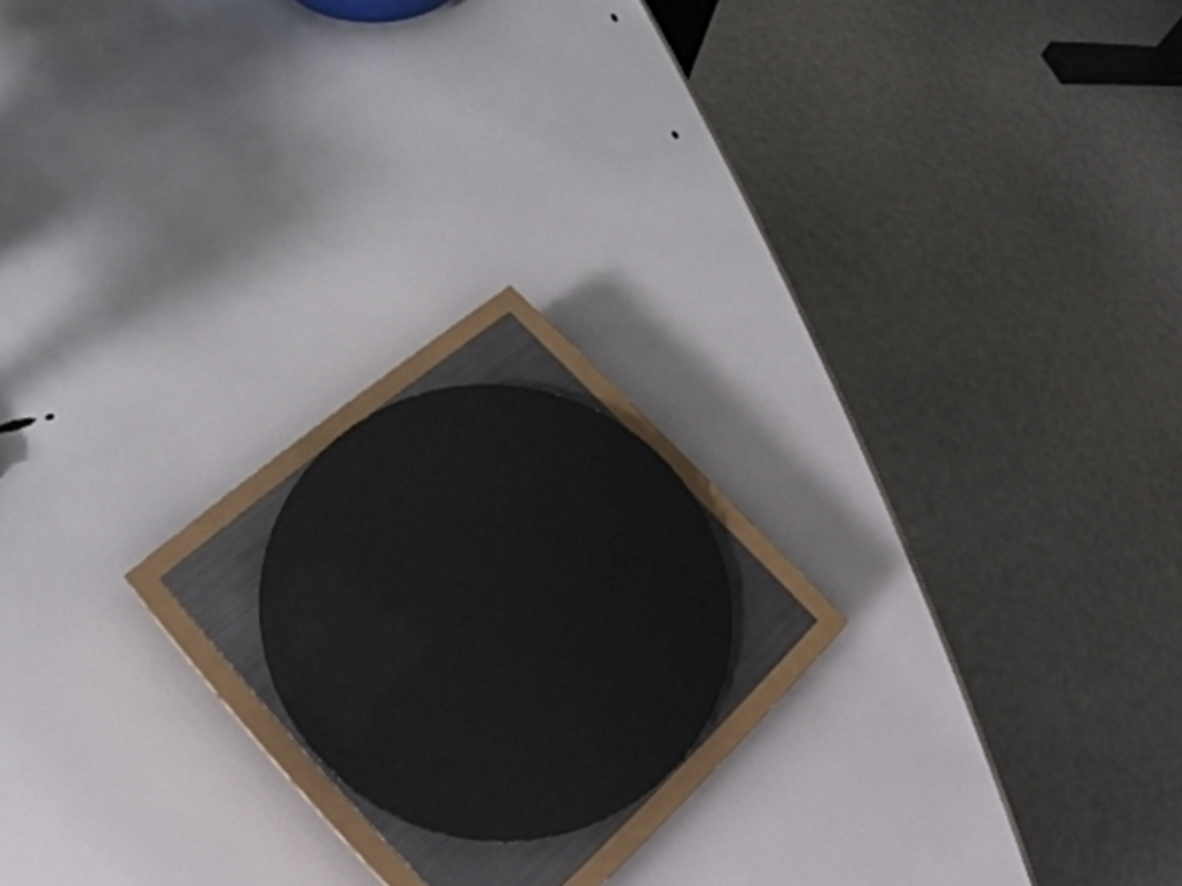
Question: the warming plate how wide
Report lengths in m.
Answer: 0.100

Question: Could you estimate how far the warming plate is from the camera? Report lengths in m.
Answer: 0.179

